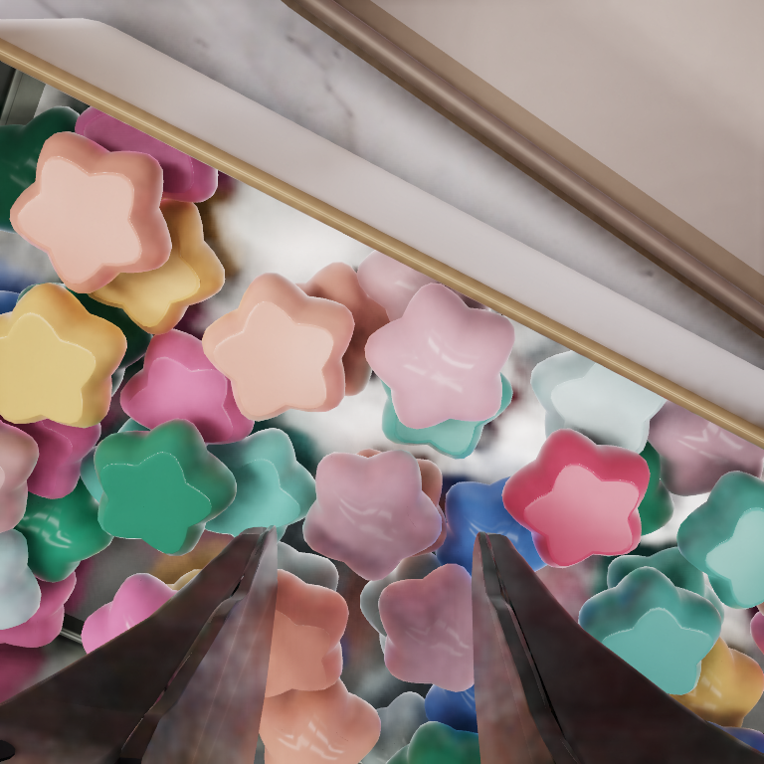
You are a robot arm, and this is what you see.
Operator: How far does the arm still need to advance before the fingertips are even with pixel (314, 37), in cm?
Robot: The forward offset of pixel (314, 37) from the gripper's fingertips along the gripper's axis is 6.2 cm.
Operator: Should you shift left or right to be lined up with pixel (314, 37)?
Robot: To reach pixel (314, 37), the hand has to go left.
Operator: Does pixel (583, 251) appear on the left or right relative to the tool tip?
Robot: To center on pixel (583, 251), the arm must translate right.
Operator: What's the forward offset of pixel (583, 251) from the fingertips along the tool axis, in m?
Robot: Only counting the approach direction, pixel (583, 251) is forward of the fingertip plane by 0.047 m.
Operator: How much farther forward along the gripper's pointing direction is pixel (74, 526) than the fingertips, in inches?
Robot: The forward offset of pixel (74, 526) from the gripper's fingertips along the gripper's axis is 0.5 in.
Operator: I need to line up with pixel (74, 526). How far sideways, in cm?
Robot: The arm's lateral step to align the jaws with pixel (74, 526) is 5.5 cm to the left.
